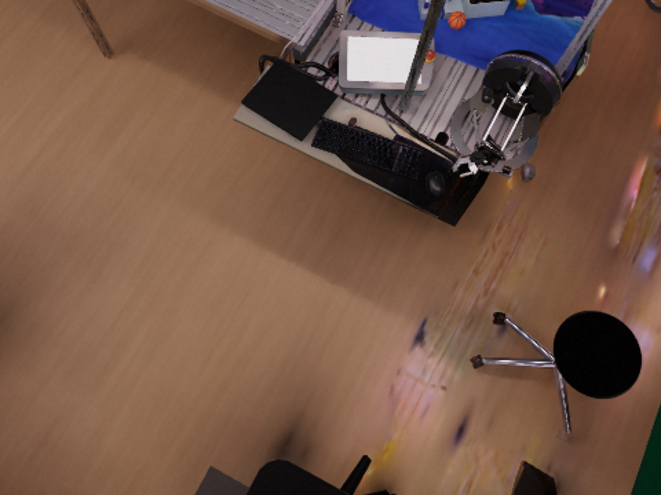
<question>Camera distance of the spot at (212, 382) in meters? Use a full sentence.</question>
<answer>The z-distance from the camera to the spot at (212, 382) is 2.29 m.</answer>
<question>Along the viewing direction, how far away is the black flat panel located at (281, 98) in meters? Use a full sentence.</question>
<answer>The black flat panel located at (281, 98) lies at roughly 1.83 m from the camera.</answer>
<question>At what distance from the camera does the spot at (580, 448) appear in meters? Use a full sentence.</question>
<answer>From where the picture was taken, the spot at (580, 448) is about 2.24 m away.</answer>
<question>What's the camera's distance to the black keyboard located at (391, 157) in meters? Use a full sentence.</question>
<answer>Seen from the camera, the black keyboard located at (391, 157) lies at a depth of 1.77 m.</answer>
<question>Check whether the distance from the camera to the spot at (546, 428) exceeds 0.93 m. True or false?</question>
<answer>true</answer>
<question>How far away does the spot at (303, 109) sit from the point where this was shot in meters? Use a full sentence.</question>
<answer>The distance from the camera to the spot at (303, 109) is 1.82 m.</answer>
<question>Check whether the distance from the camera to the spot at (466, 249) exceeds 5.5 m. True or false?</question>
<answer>false</answer>
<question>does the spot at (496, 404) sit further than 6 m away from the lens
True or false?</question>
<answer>false</answer>
